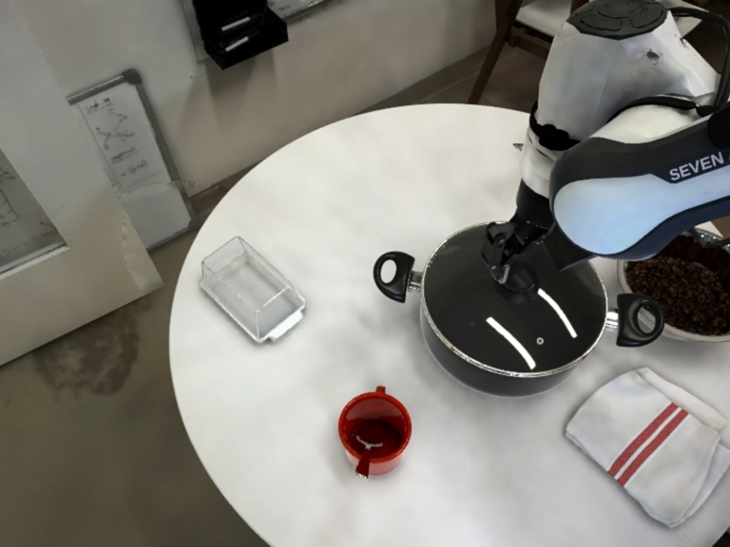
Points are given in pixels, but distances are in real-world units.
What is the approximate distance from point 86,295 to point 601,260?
54.60 inches

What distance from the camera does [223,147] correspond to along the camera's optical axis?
187.5cm

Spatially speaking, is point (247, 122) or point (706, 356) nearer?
point (706, 356)

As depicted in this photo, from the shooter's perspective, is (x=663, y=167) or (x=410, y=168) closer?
(x=663, y=167)

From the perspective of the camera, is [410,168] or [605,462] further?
[410,168]

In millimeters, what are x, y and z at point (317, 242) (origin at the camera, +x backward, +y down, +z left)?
(-1008, -53, 82)

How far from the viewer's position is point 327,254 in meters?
0.99

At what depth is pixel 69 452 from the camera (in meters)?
1.54

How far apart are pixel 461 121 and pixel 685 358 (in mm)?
584

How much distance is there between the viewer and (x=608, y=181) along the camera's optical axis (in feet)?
1.38

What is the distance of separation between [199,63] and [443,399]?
1226 millimetres

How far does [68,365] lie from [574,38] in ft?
5.46

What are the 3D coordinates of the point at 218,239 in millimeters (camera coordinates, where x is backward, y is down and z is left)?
(-1015, -59, 256)

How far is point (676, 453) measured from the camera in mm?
787

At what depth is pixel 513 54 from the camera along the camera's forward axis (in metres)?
2.48

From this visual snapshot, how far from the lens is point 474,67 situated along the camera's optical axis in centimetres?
239.6

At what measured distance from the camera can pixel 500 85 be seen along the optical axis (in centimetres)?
237.0
